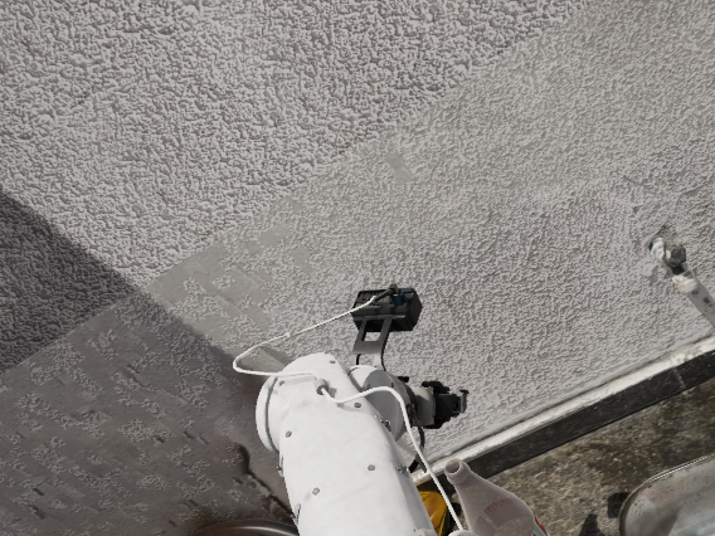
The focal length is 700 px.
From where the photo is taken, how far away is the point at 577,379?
109.6cm

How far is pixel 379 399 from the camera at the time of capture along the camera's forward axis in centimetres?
54.7

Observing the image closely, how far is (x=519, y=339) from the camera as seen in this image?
3.441 ft

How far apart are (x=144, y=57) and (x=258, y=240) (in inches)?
10.35

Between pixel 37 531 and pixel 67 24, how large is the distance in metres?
0.895

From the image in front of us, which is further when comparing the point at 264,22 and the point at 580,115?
the point at 580,115

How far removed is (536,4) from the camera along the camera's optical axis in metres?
0.805

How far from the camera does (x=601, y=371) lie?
3.576 feet

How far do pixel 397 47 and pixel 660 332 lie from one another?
0.591m

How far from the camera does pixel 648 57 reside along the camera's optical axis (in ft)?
2.739

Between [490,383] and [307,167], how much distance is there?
1.501 ft

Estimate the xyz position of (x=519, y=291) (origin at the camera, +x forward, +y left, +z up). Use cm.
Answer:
(100.3, -23.3, -3.5)

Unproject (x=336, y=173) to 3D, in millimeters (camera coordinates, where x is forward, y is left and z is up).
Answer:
(897, 26, 118)

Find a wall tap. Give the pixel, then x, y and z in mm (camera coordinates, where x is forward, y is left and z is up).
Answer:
(671,259), at (896, -404, 9)

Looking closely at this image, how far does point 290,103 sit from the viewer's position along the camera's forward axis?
0.850 m

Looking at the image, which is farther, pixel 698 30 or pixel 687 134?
pixel 687 134

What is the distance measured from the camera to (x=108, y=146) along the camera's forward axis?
866 millimetres
